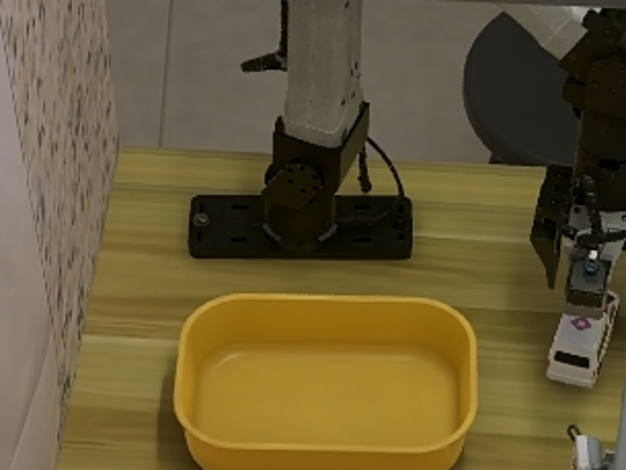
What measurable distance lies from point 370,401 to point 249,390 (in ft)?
0.337

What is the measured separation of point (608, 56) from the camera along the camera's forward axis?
1730 millimetres

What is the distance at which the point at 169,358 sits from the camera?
6.459 ft

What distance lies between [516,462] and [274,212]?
0.317 meters

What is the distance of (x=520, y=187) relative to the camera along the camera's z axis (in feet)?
6.902

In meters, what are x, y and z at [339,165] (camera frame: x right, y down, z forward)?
(0.022, -0.058, 1.937)

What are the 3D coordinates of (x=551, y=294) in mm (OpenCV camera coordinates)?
(208, 52, 2015)

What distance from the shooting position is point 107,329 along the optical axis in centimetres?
199.1

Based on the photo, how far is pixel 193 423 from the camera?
1910 millimetres

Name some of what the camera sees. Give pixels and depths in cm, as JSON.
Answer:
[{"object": "yellow storage tray", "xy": [302, 419], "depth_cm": 191.9}]

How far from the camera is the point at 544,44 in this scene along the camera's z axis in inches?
68.95

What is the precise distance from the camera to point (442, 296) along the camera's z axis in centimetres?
201.5

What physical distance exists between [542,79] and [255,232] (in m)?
0.659

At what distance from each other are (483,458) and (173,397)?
0.857ft

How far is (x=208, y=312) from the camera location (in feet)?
6.325
